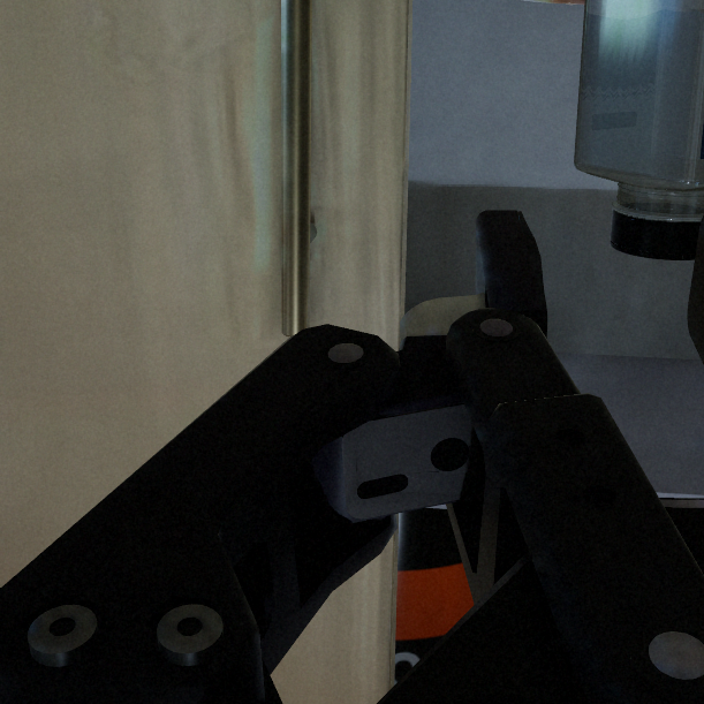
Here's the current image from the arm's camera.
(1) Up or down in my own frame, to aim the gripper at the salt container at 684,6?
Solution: down
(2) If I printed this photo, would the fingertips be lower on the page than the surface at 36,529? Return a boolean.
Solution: false
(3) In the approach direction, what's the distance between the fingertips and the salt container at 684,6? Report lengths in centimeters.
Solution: 31.1 centimeters
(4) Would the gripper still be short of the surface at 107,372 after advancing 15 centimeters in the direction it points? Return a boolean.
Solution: true
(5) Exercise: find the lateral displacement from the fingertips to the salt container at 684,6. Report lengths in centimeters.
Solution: right by 8.7 centimeters
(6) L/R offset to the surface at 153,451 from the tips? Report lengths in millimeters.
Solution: left by 159 millimeters
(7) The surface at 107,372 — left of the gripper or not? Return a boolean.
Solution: true
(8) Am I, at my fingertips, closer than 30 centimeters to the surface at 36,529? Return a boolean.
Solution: false
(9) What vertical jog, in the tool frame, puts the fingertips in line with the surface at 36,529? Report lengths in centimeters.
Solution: down by 26.1 centimeters
